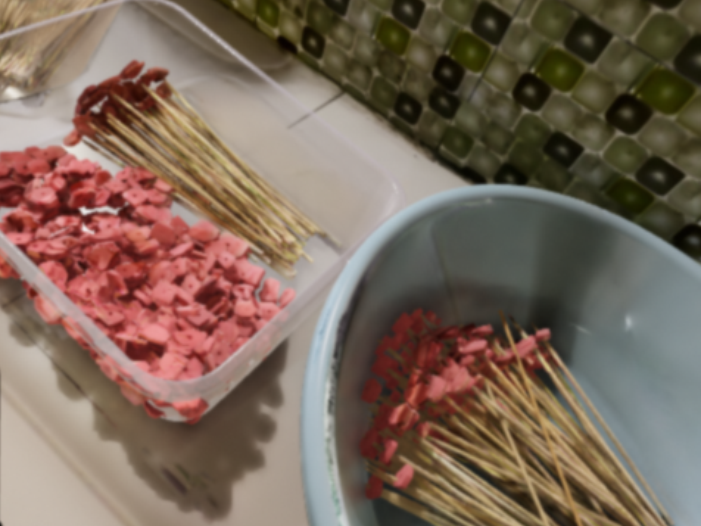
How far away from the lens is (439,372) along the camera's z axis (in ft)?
1.122

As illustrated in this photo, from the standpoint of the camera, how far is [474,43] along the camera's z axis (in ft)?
1.460

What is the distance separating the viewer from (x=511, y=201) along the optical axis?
1.164 ft

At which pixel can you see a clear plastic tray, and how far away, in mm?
(357, 193), 392 mm

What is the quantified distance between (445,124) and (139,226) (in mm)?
297

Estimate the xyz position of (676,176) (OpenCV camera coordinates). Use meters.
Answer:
(0.257, -0.068, 0.409)

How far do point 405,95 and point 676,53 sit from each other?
23.0cm

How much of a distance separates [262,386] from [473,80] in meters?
0.319

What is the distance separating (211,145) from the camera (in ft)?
1.396

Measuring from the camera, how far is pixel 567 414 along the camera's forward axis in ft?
1.239

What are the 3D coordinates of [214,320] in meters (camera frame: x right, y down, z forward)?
(-0.084, 0.036, 0.324)

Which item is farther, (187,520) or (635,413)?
(635,413)

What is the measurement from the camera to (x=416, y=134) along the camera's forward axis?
0.535 metres

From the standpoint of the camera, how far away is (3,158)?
0.387 metres

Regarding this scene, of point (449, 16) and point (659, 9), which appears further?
point (449, 16)

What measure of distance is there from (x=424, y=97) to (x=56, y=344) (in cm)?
37.5

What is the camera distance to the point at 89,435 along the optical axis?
30.7 cm

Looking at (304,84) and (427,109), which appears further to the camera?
(304,84)
